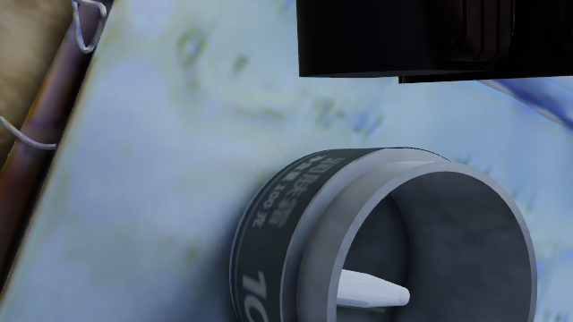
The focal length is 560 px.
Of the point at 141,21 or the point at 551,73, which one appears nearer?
the point at 551,73

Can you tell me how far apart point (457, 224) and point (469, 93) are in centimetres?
5.2

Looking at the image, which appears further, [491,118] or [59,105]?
[491,118]

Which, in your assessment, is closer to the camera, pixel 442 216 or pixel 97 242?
pixel 97 242

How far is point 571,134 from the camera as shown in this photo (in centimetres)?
19.9

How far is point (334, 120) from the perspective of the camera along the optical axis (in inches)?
6.12

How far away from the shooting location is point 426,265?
16.0 centimetres

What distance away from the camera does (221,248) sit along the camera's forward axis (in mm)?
141

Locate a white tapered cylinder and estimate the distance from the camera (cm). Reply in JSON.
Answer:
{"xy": [371, 295], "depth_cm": 14.8}

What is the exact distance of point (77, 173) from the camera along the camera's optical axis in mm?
121

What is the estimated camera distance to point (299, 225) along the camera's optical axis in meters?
0.12

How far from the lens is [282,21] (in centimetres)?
14.4

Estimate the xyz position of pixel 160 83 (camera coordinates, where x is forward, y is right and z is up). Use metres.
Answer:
(0.130, -0.029, 0.018)

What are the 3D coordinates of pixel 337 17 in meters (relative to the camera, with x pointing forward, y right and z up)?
(0.043, 0.004, 0.011)

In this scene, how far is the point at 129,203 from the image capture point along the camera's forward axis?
0.420 ft

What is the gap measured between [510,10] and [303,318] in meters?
0.08

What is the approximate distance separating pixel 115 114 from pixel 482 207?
8.8cm

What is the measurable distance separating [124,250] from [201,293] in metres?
0.02
